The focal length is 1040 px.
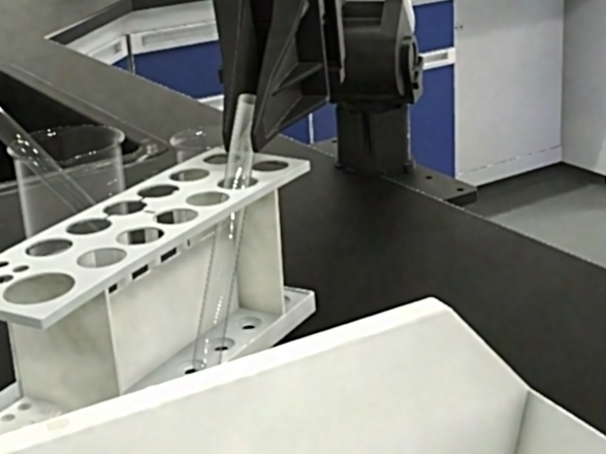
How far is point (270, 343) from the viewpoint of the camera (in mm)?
601

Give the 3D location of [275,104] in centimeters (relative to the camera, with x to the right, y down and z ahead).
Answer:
(-1.6, -7.1, 59.7)

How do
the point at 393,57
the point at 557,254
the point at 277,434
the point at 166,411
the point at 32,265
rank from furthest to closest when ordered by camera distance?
the point at 393,57 > the point at 557,254 > the point at 32,265 > the point at 277,434 > the point at 166,411

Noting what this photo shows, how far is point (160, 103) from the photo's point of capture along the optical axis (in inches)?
44.72

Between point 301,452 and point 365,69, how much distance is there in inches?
19.48

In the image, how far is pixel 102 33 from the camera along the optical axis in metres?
1.838

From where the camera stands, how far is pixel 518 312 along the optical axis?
0.625 meters

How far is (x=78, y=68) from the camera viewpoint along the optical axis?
132.5 cm

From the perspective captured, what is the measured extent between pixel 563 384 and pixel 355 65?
0.359 m

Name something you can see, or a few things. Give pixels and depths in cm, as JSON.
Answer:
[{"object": "glass tube", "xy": [221, 259], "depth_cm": 55.8}]

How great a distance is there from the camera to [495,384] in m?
0.412

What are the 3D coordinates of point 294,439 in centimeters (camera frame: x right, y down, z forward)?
(-0.3, 7.4, 36.9)

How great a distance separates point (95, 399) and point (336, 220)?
0.318 m

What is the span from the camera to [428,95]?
7.694 feet

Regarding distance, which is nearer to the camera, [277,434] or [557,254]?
[277,434]

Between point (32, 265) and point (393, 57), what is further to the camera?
point (393, 57)

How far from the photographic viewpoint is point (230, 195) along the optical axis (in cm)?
55.9

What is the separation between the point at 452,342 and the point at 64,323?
0.197 metres
